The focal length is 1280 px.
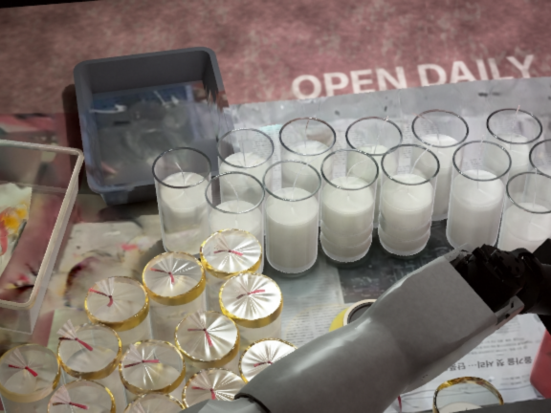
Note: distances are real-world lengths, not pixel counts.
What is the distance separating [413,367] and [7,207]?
2.745ft

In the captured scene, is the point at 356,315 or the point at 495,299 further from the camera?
the point at 356,315

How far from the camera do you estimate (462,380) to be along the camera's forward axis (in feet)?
4.958

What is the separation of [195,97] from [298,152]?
321mm

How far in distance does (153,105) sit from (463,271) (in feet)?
2.770

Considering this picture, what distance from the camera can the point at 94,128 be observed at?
2.023 metres

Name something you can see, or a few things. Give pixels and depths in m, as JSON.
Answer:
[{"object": "clear storage box", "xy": [19, 165], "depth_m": 1.935}, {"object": "white candle", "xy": [298, 207], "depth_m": 1.730}]

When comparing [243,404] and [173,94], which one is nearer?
[243,404]

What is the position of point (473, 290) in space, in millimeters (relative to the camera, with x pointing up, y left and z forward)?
(-89, -211, 1362)

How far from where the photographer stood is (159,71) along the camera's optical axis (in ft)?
6.908

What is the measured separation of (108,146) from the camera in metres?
2.015

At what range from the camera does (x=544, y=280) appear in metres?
1.397

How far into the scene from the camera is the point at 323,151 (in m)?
1.781

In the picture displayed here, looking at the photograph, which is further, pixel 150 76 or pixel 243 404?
pixel 150 76

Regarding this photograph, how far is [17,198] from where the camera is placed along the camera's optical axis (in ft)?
6.282

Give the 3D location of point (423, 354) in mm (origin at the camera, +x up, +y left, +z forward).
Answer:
(-147, -147, 1269)

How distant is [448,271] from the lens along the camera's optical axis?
133.5cm

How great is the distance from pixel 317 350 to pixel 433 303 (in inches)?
5.46
